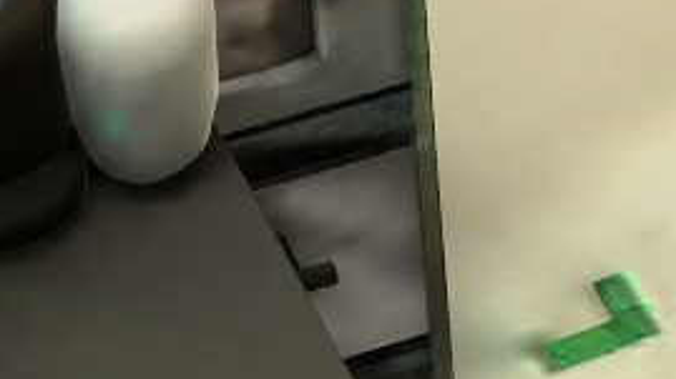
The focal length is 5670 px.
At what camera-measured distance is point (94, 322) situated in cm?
216.4

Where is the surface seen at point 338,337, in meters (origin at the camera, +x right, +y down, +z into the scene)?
(0.000, 0.080, 3.062)

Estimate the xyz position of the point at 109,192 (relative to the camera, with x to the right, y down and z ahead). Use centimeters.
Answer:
(-9.0, 0.1, 221.8)

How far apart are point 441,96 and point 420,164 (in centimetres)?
32.9

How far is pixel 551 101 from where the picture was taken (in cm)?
331.5

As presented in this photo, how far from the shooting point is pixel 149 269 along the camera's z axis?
85.98 inches

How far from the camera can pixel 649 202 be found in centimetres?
324.7

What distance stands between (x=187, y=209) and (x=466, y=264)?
1.020m

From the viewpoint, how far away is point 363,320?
306.0 cm

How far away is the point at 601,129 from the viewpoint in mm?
3295

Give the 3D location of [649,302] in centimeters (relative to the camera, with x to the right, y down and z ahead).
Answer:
(17.5, 6.4, 318.5)

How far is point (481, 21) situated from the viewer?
132.76 inches

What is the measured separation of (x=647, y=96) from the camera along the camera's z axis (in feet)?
10.870

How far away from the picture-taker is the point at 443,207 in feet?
10.679

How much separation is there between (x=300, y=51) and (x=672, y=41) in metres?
0.467
